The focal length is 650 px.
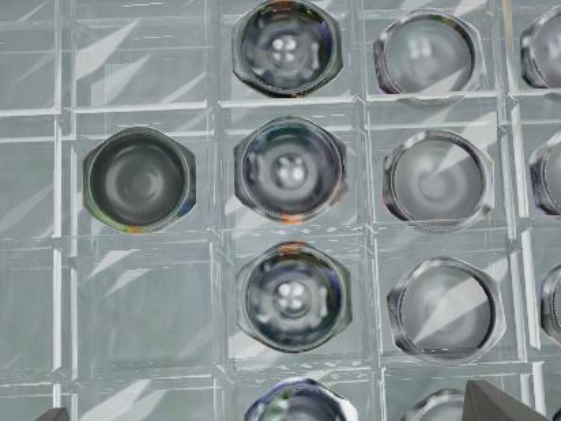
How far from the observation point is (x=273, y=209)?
0.995ft

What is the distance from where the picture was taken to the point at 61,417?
105 mm

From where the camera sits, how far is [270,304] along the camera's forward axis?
0.981 feet

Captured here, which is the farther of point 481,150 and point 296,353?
point 481,150

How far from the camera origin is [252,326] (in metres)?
0.288

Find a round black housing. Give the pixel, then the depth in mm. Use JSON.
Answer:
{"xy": [271, 49], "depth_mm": 315}

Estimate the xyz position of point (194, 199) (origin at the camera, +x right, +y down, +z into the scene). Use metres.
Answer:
(-0.040, -0.005, 0.297)

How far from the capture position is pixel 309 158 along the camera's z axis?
12.17 inches

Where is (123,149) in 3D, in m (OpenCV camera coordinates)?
(-0.074, -0.029, 0.307)

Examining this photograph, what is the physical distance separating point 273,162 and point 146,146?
0.198 feet

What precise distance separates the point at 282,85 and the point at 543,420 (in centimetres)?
24.5

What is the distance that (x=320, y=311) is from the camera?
0.299 meters

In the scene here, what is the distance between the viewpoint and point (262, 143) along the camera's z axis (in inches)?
12.12

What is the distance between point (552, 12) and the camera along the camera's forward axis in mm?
319

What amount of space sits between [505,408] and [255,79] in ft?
0.764

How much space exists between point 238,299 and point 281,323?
0.024 m

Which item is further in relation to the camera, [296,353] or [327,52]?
[327,52]
